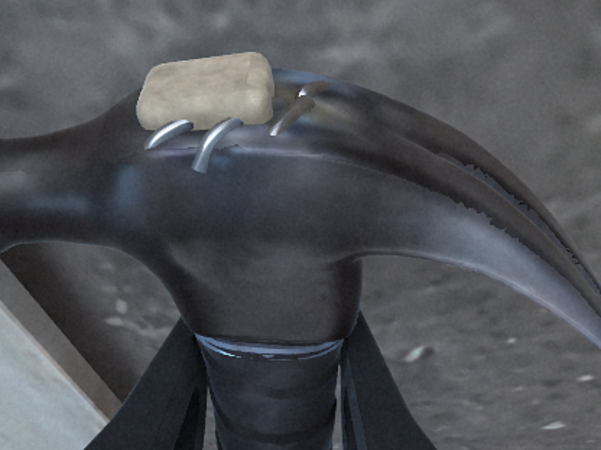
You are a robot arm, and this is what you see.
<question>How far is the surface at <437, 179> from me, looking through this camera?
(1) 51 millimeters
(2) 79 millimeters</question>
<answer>(2) 79 millimeters</answer>
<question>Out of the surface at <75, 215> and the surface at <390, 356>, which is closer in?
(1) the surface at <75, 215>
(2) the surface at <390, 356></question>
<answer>(1) the surface at <75, 215></answer>
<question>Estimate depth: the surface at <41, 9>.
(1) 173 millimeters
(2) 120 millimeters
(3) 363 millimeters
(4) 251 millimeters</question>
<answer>(2) 120 millimeters</answer>
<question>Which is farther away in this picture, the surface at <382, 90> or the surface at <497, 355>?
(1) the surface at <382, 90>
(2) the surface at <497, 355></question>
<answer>(2) the surface at <497, 355></answer>
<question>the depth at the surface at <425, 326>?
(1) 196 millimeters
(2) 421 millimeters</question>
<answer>(1) 196 millimeters</answer>
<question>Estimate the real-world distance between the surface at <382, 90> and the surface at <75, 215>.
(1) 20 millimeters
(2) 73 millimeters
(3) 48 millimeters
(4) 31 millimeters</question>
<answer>(2) 73 millimeters</answer>
